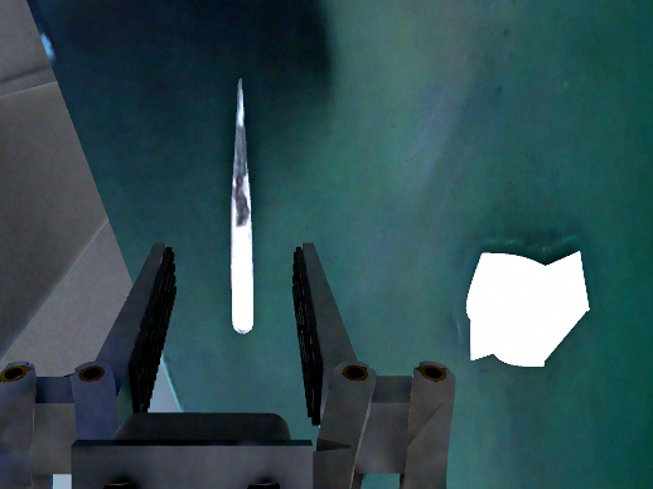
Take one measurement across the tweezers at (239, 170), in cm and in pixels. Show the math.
True size ≈ 12.7 cm
Edge pixels: (238, 81), (243, 332)
Size in pixels = √((243 − 238)² + (332 − 81)²) = 251 px
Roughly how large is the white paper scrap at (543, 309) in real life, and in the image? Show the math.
True size ≈ 6.1 cm
Edge pixels: (466, 311), (588, 308)
Size in pixels = √((588 − 466)² + (311 − 308)²) = 122 px
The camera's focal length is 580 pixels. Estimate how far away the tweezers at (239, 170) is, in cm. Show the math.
Depth = focal length × true size / size in pixels = 580 × 12.7 / 251 = 29.3 cm
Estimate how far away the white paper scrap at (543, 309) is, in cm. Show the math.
Depth = focal length × true size / size in pixels = 580 × 6.1 / 122 = 29.0 cm
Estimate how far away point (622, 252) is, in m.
0.291
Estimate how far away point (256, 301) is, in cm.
30.2
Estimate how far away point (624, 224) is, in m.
0.286
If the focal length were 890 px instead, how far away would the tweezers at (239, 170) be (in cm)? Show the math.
Depth = focal length × true size / size in pixels = 890 × 12.7 / 251 = 45.0 cm
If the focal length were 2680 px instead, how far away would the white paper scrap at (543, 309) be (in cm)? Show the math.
Depth = focal length × true size / size in pixels = 2680 × 6.1 / 122 = 134.0 cm
